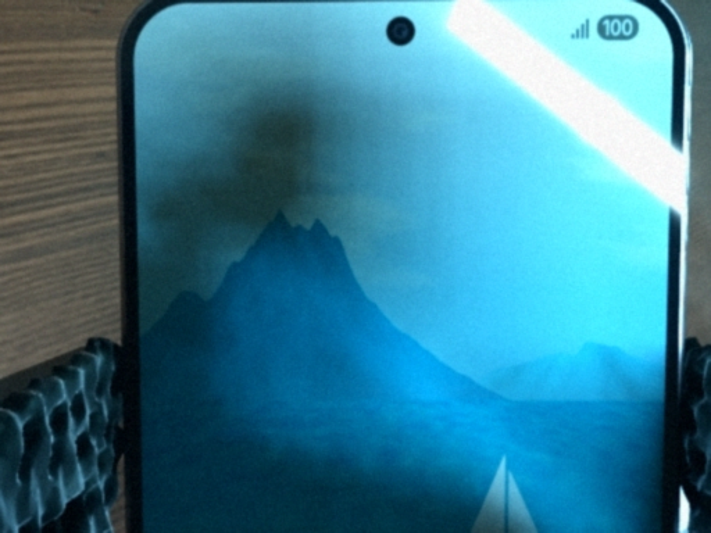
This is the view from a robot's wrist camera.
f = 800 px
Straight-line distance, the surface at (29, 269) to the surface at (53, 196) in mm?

20mm

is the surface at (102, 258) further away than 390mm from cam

nope

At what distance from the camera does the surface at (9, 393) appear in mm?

76mm

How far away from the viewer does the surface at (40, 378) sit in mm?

82mm

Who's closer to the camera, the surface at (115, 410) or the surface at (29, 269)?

the surface at (115, 410)

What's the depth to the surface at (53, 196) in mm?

201mm

